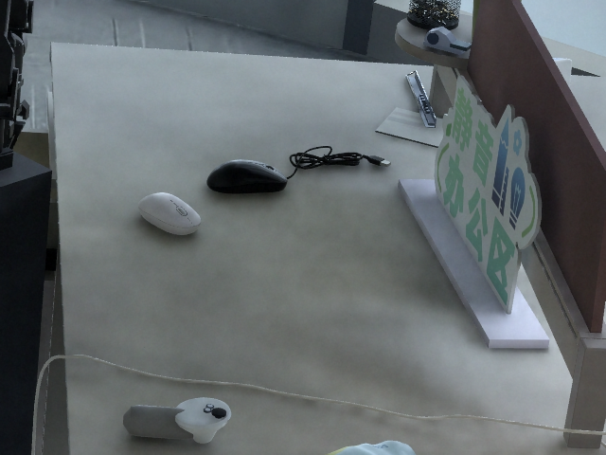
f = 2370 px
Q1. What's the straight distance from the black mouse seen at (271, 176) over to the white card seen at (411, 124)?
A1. As the crow flies, the black mouse seen at (271, 176) to the white card seen at (411, 124) is 37cm.

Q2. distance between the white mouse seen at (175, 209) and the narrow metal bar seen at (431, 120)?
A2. The segment joining the white mouse seen at (175, 209) and the narrow metal bar seen at (431, 120) has a length of 59cm.

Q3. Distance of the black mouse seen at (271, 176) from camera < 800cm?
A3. Yes

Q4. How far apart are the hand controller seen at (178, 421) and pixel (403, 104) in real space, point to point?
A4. Going straight from the hand controller seen at (178, 421) to pixel (403, 104) covers 115cm.

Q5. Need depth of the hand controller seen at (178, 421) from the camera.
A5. From the look of it, the hand controller seen at (178, 421) is 267cm from the camera.

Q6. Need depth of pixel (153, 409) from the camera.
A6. The camera is separated from pixel (153, 409) by 268cm.

